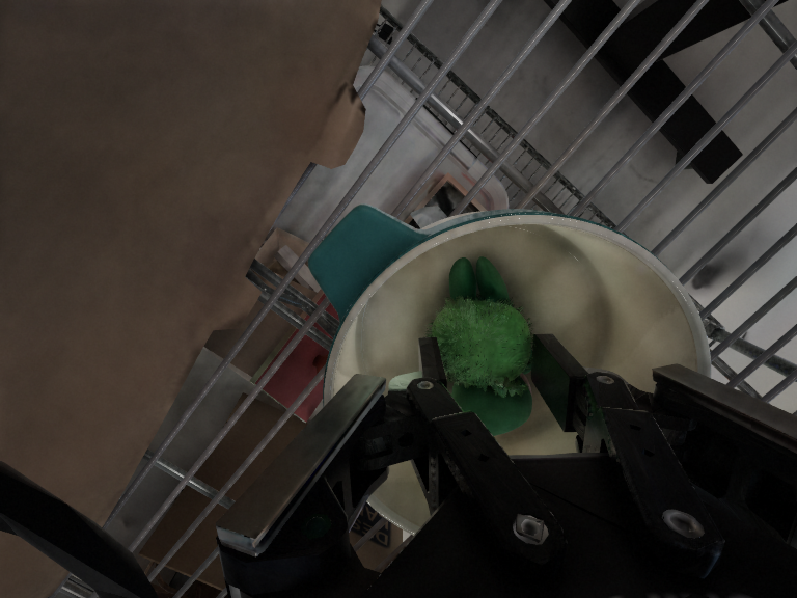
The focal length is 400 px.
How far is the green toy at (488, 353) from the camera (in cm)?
16.7
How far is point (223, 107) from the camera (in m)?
0.13
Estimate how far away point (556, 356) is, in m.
0.14
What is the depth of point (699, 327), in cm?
12.2
